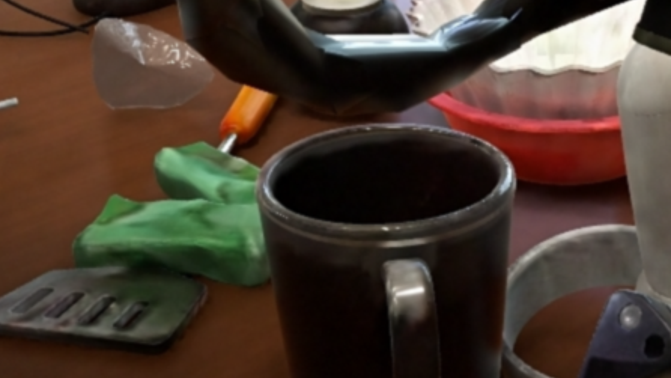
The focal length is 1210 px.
Prompt: Assess if the slotted spatula located at 164,288 is at a larger distance from the camera than the dark mug located at 337,208.
Response: Yes.

Prompt: Measure the clear plastic scrap located at 118,45 to the green crumpled cloth located at 220,252, straight line.
Response: 0.169 m.

Prompt: Which is nearest the camera out of the clear plastic scrap located at 118,45 and the spot at pixel 77,359?
Response: The spot at pixel 77,359.

Prompt: How much more remote from the camera is the spot at pixel 83,70 than the green crumpled cloth located at 220,252?
Response: 0.219 m.

